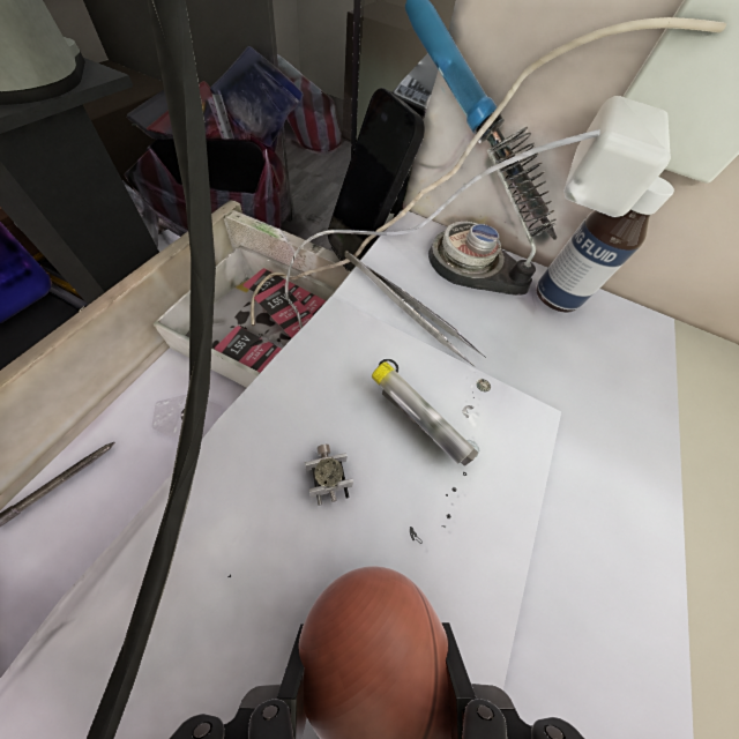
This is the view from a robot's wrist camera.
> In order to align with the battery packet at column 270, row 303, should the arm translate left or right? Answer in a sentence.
To center on the battery packet at column 270, row 303, the arm must translate left.
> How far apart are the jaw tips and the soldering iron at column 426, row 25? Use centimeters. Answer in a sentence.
Distance from the claw tips to the soldering iron at column 426, row 25 is estimated at 39.2 cm.
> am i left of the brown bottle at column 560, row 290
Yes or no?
yes
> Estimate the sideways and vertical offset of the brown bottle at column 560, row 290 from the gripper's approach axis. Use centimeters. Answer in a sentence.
The alignment correction needed for the brown bottle at column 560, row 290 in gripper coordinates is 16.8 cm to the right and 20.8 cm up.
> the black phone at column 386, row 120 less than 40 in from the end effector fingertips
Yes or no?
yes
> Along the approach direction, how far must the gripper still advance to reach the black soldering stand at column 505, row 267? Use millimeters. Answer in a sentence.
The forward distance from the fingertips along the gripper's pointing direction to the black soldering stand at column 505, row 267 is 147 mm.
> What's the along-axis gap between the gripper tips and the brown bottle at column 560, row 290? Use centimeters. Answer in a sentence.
The along-axis distance from the fingertips to the brown bottle at column 560, row 290 works out to 12.3 cm.
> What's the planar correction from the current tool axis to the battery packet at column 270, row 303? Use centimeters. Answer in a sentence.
The in-plane displacement from the gripper axis to the battery packet at column 270, row 303 amounts to 13.1 cm to the left and 23.8 cm up.
